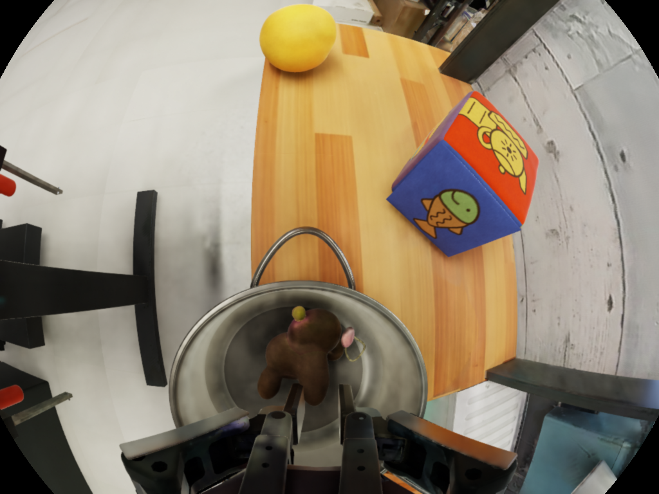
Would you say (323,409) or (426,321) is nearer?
(323,409)

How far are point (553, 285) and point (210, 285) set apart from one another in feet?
2.49

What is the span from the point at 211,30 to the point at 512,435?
1.61 metres

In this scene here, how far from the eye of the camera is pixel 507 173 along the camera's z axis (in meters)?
0.12

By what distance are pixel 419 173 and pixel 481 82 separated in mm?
220

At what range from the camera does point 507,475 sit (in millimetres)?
40

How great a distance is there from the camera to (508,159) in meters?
0.13

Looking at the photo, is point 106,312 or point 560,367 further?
point 106,312

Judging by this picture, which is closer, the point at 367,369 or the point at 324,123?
the point at 367,369

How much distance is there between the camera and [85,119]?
63.7 cm

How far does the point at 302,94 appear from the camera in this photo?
192 mm

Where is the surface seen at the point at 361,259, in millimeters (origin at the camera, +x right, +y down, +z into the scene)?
(23, 9, 180)

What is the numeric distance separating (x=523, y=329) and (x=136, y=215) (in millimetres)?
917

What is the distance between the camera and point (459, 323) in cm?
18.9

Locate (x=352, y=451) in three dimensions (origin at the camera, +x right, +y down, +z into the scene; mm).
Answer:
(8, 67, 65)

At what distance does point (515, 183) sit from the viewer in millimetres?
125

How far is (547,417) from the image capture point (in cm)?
13.9
